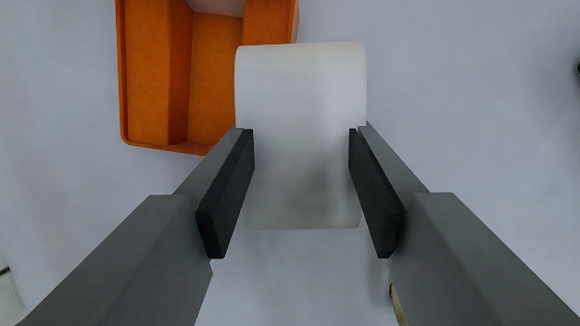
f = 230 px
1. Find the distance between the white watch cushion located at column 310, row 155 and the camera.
76 millimeters
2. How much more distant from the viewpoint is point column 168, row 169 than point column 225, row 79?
30 millimeters
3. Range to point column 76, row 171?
199 millimeters
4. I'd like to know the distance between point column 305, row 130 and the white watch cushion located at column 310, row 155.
8 millimeters
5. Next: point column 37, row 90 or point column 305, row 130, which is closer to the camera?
Point column 305, row 130
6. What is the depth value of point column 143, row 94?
148 millimeters
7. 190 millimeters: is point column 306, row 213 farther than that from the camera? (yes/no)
No
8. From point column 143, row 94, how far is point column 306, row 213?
134 millimeters
